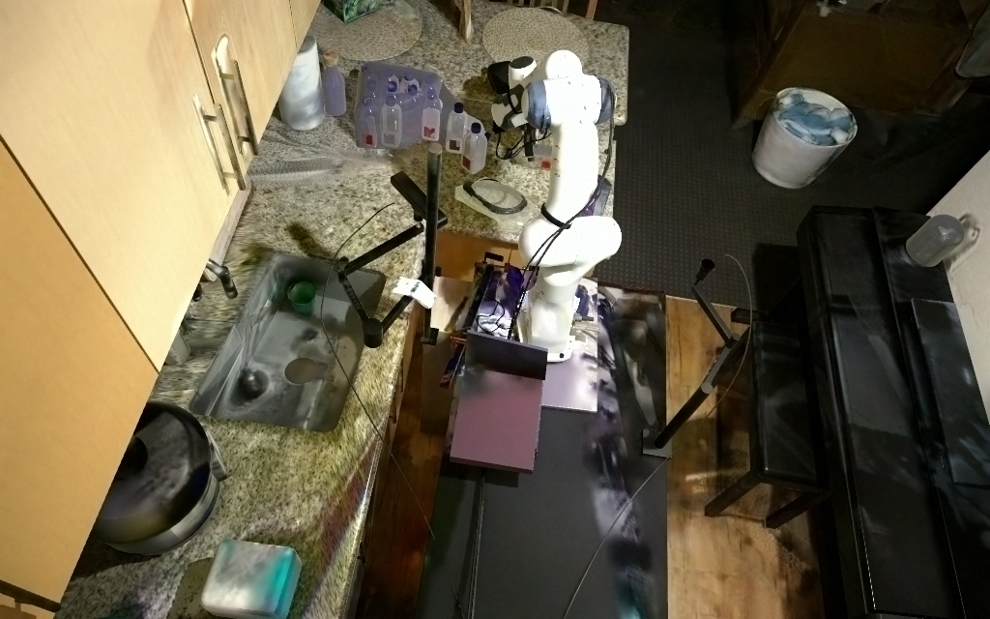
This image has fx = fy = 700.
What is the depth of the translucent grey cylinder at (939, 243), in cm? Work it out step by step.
True span: about 11.7 cm
Edges: (922, 226), (949, 253)
Span in pixels = sqrt((949 - 922)^2 + (253 - 226)^2) = 38 px
Depth = focal length * true span / span in pixels = 700 * 11.7 / 38 = 215.5 cm
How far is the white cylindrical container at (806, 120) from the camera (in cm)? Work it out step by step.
True span: about 51.0 cm
Edges: (779, 186), (826, 92)
Span in pixels = sqrt((826 - 779)^2 + (186 - 92)^2) = 105 px
Depth = focal length * true span / span in pixels = 700 * 51.0 / 105 = 340.0 cm
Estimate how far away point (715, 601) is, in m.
2.444
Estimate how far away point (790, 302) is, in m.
2.917
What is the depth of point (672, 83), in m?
3.887
